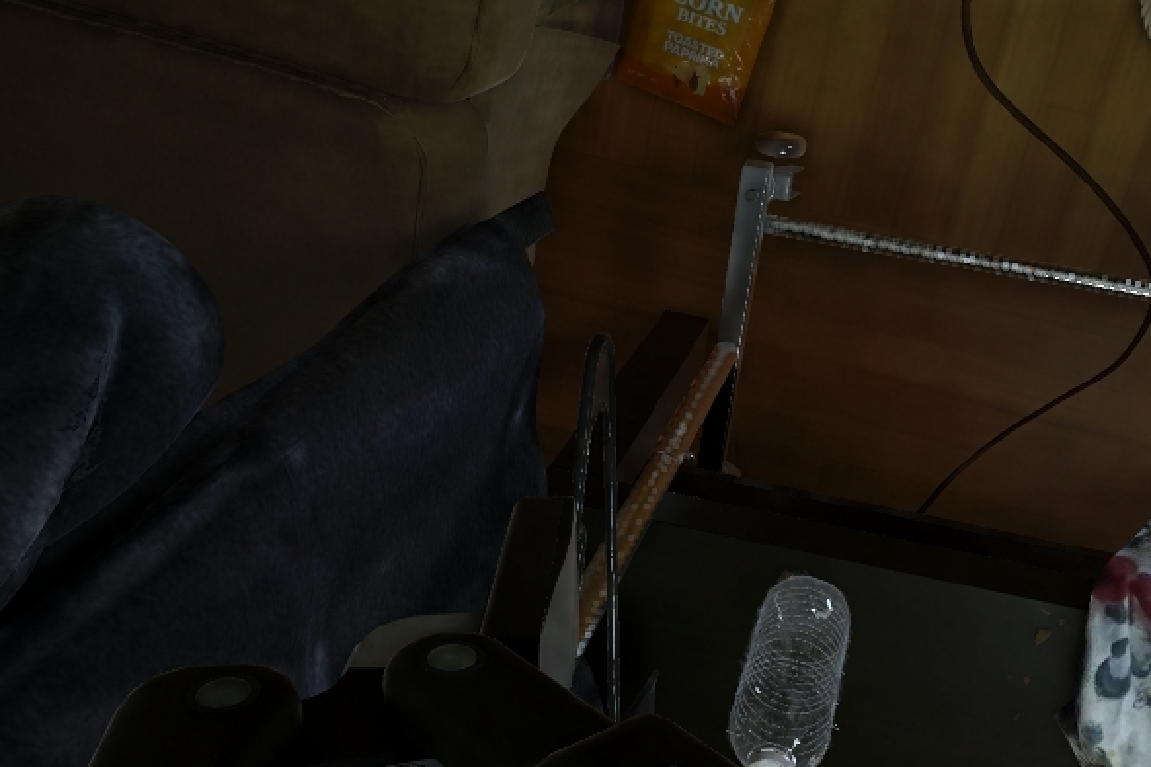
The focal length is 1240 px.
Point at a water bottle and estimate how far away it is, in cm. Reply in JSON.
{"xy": [785, 660], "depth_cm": 79.4}
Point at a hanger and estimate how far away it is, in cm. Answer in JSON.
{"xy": [601, 391], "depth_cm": 65.4}
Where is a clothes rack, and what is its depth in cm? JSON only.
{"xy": [705, 391], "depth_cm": 108.9}
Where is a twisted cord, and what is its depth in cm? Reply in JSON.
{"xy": [1148, 16], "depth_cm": 113.1}
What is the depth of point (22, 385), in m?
0.336
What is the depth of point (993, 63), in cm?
118.2
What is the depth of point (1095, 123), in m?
1.186
